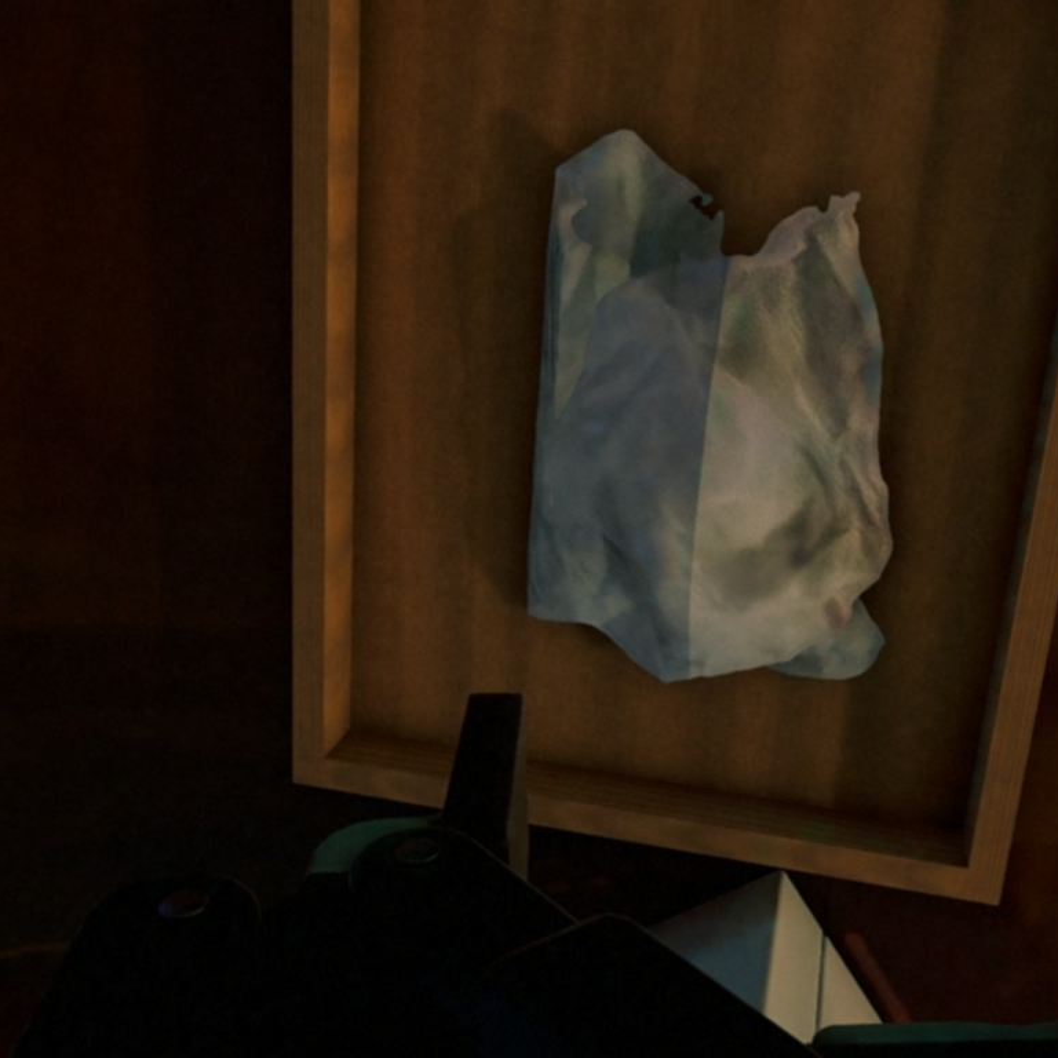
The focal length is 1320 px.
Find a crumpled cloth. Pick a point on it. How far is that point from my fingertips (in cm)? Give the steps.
Where the fingertips would meet: pixel (831, 719), depth ≈ 17.1 cm
Crumpled cloth: pixel (768, 504), depth ≈ 28.0 cm
Forward = object depth − fingertip depth = 28.0 − 17.1 = 10.9 cm
Right of the fingertips ≈ 0.6 cm
Down from the fingertips ≈ -3.0 cm
Straight-line distance = √(forward² + right² + down²) = √(10.9² + 0.6² + (-3.0)²) = 11.3 cm
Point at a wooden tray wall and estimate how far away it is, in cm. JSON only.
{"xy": [328, 314], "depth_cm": 29.0}
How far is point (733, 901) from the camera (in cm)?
33.1
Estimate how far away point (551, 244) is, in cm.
28.1
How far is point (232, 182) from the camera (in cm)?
31.1
